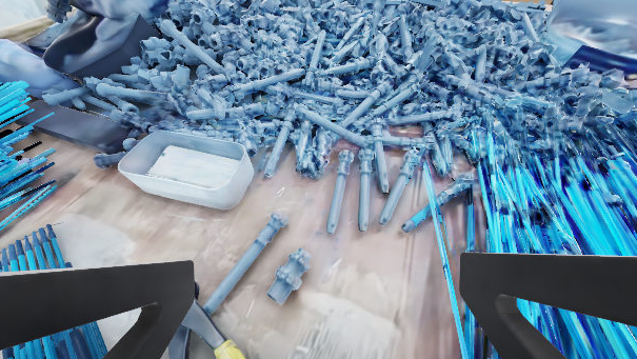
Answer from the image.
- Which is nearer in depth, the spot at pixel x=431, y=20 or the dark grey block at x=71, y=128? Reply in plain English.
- In the depth comparison of the spot at pixel x=431, y=20 and the dark grey block at x=71, y=128, the closer one is the dark grey block at x=71, y=128.
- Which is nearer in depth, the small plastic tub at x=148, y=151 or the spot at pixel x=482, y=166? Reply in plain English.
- In the depth comparison of the small plastic tub at x=148, y=151 and the spot at pixel x=482, y=166, the closer one is the spot at pixel x=482, y=166.
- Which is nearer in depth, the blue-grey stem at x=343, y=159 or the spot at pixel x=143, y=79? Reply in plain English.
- In the depth comparison of the blue-grey stem at x=343, y=159 and the spot at pixel x=143, y=79, the closer one is the blue-grey stem at x=343, y=159.
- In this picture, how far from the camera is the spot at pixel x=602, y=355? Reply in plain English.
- The camera sees the spot at pixel x=602, y=355 at a depth of 10.5 cm.
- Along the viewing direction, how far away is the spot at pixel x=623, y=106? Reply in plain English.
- The distance between the lens and the spot at pixel x=623, y=106 is 17.7 cm.
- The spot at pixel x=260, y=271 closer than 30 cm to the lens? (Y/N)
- Y
